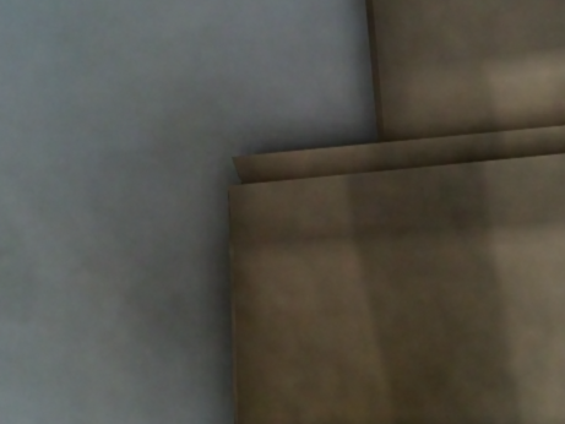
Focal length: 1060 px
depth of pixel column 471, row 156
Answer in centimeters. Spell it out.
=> Eleven centimetres
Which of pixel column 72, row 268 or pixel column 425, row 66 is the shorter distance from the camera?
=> Pixel column 425, row 66
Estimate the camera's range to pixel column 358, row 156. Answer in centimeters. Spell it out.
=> Twelve centimetres
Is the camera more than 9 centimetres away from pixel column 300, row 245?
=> Yes
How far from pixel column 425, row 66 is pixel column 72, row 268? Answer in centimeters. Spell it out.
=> Six centimetres
